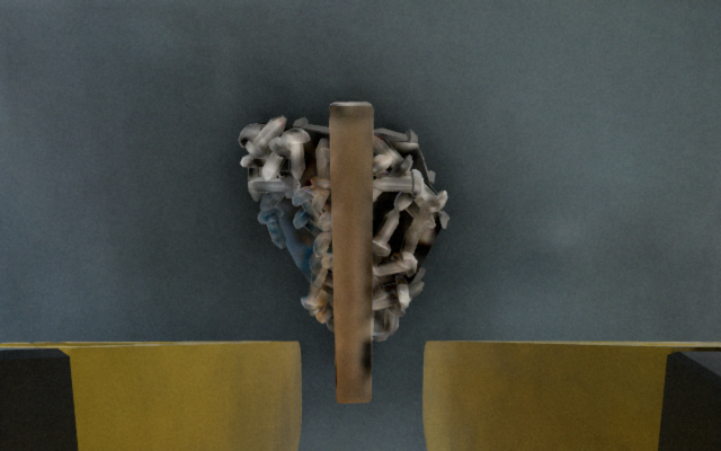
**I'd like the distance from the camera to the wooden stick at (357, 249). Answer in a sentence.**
The camera is 7.0 cm from the wooden stick at (357, 249).

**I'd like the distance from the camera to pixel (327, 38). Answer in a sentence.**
The camera is 7.4 cm from pixel (327, 38).

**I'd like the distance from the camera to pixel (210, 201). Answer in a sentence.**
The camera is 8.1 cm from pixel (210, 201).

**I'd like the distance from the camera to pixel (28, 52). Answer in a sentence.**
The camera is 7.2 cm from pixel (28, 52).

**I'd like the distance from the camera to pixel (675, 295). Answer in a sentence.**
The camera is 9.1 cm from pixel (675, 295).

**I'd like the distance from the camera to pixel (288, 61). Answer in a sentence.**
The camera is 7.4 cm from pixel (288, 61).

